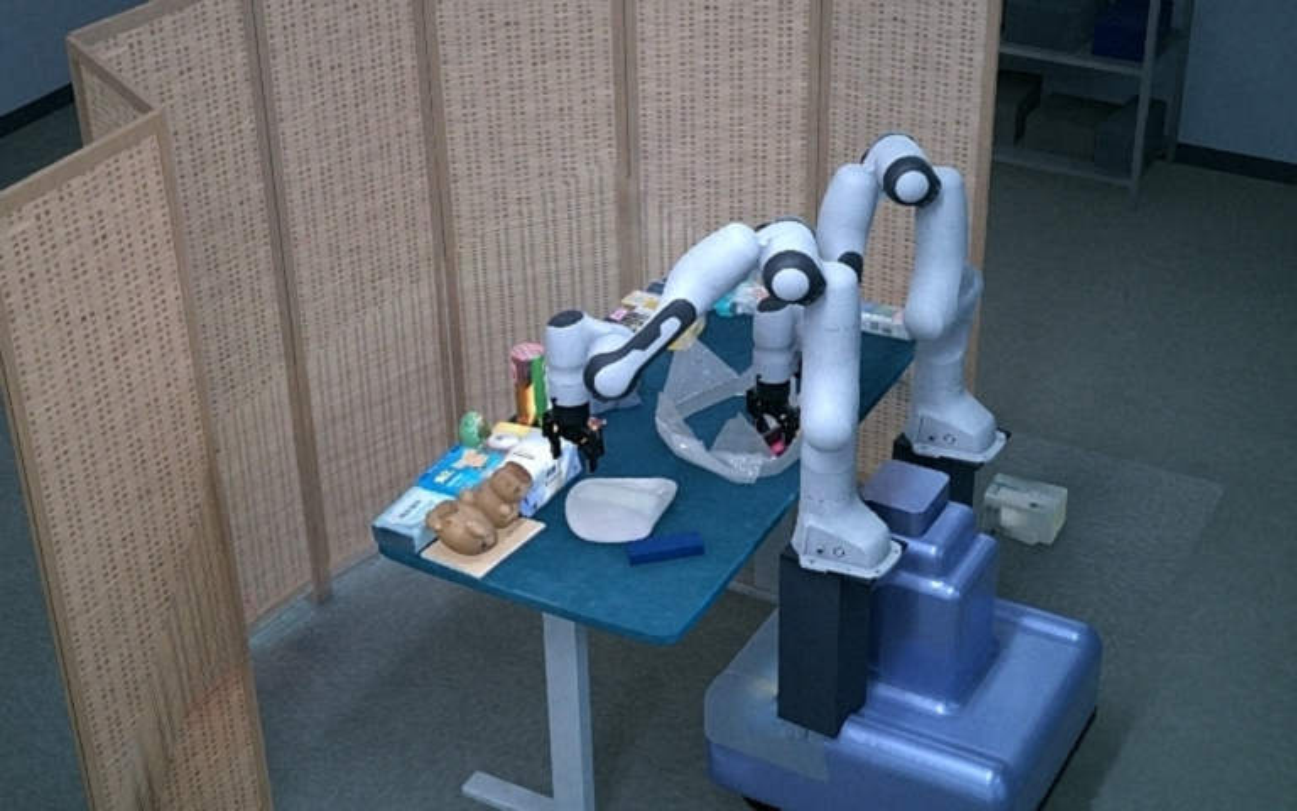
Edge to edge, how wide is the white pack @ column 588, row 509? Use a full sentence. The width across the white pack @ column 588, row 509 works out to 0.20m.
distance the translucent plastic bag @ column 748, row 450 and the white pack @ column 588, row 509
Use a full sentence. The translucent plastic bag @ column 748, row 450 and the white pack @ column 588, row 509 sit about 0.38m from each other.
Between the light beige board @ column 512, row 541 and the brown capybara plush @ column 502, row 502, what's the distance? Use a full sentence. The brown capybara plush @ column 502, row 502 lies at a distance from the light beige board @ column 512, row 541 of about 0.09m.
